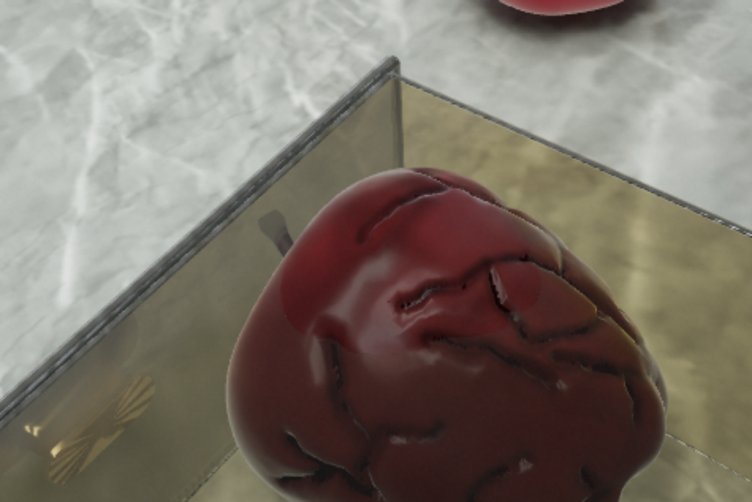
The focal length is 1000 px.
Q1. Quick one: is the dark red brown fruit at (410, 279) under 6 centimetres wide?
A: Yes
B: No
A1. A

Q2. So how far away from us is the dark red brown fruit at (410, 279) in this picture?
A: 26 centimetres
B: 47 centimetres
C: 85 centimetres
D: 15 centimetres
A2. D

